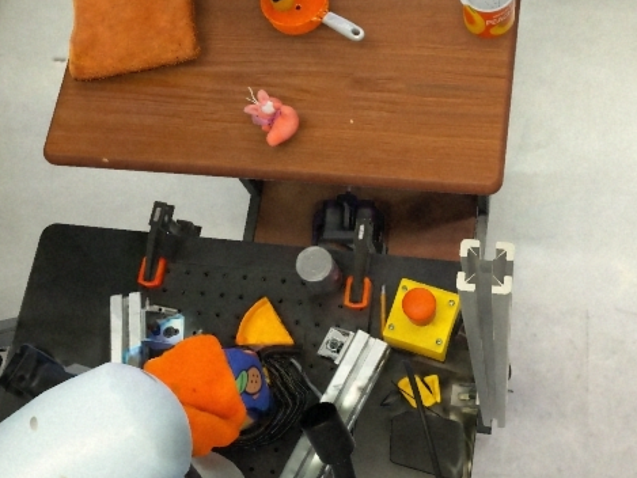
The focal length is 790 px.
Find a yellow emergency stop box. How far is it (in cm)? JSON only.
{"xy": [429, 315], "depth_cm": 85.4}
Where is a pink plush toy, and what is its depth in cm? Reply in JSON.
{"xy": [273, 113], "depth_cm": 98.1}
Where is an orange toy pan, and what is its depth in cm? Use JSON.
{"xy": [317, 2], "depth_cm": 105.0}
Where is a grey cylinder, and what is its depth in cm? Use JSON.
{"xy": [326, 274], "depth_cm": 91.0}
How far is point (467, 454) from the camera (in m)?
0.903
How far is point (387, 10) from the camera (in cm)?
103.8
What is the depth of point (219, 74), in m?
1.043
